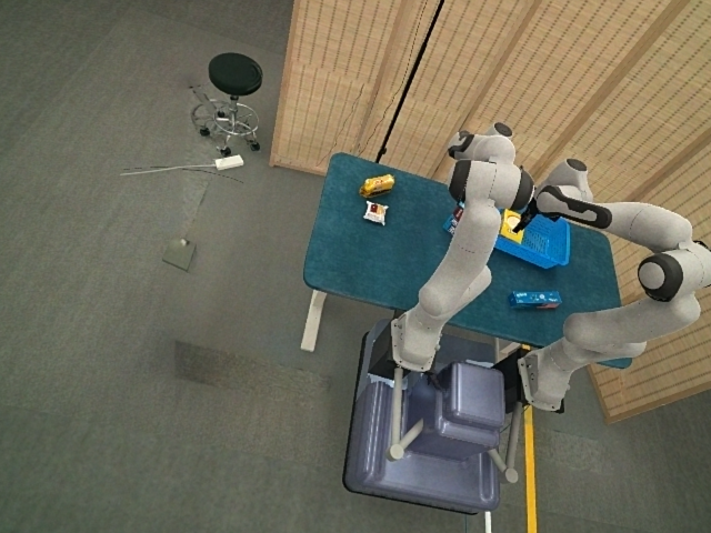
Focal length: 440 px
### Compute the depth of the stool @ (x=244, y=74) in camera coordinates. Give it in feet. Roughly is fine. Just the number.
8

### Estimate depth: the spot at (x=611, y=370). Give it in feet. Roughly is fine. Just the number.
8

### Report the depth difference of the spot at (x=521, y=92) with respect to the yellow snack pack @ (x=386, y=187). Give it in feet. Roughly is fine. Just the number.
1

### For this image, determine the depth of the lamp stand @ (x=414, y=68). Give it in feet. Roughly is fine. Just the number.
6

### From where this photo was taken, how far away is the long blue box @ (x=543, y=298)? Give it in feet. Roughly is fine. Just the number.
6

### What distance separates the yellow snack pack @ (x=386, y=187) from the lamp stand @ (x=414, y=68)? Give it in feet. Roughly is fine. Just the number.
2

